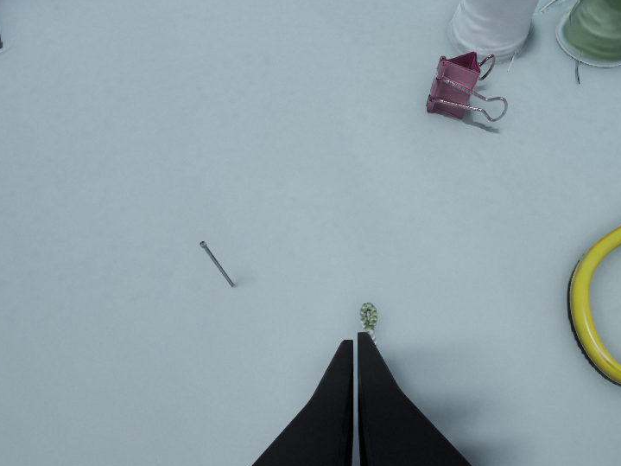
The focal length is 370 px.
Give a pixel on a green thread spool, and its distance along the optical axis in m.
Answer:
(599, 18), 0.193 m

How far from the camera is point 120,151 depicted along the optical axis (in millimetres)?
220

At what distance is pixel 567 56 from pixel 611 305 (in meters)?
0.157

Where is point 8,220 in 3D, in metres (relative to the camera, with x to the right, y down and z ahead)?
(-0.148, -0.006, 0.209)

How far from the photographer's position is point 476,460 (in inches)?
5.37

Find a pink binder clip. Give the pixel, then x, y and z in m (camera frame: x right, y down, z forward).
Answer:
(457,95), at (0.079, -0.073, 0.192)

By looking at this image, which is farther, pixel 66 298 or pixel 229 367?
pixel 66 298

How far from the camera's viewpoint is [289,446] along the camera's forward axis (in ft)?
0.199

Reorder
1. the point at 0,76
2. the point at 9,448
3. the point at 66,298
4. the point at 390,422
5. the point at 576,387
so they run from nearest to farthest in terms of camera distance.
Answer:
the point at 390,422
the point at 576,387
the point at 9,448
the point at 66,298
the point at 0,76

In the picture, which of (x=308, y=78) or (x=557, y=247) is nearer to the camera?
(x=557, y=247)

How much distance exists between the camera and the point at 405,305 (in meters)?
0.165

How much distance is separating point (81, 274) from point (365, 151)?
15.2 cm

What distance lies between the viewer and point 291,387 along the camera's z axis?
15.8 centimetres

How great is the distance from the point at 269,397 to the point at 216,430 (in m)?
0.024

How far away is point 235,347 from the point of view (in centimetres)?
16.8

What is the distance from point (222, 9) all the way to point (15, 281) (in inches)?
7.81

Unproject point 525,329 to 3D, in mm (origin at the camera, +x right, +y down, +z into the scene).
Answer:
(97, 44, 153)

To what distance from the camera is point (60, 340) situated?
0.589ft

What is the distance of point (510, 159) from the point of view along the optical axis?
7.47 inches
